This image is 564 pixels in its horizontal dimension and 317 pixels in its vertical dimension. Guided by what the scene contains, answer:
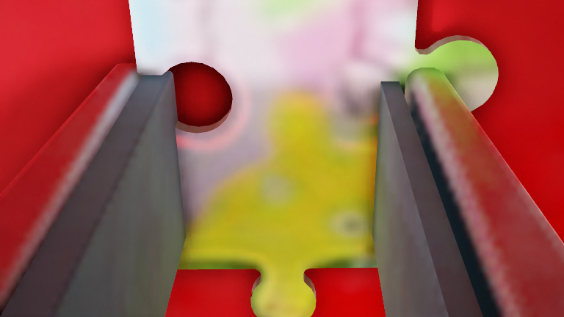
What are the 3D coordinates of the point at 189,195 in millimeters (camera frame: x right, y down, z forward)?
(-11, 4, 80)

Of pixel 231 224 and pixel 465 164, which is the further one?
pixel 231 224

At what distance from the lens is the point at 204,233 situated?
0.082m

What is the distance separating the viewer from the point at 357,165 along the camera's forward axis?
0.253 feet

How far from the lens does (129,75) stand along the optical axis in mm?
71

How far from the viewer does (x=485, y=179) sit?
0.164 ft

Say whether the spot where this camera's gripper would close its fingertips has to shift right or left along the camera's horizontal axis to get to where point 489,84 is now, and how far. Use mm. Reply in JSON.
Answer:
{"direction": "right", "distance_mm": 23}

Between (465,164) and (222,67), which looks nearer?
(465,164)

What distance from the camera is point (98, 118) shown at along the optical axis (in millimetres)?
61

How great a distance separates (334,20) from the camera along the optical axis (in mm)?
69

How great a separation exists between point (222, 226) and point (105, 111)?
25 millimetres

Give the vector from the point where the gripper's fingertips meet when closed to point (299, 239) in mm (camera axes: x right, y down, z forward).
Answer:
(3, 11, 3)

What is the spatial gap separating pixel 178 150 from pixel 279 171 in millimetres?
12

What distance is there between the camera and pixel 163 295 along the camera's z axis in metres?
0.069

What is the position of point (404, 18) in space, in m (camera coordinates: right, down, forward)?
(0.013, -0.015, 0.069)

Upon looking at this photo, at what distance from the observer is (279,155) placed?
0.252ft

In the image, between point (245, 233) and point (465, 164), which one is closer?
point (465, 164)

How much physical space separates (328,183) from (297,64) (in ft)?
0.050

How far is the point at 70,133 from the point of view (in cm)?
5.8

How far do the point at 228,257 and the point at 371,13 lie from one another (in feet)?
0.116

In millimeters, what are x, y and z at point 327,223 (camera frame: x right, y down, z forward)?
(6, 8, 81)

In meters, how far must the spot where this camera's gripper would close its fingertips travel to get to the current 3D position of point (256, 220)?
0.009
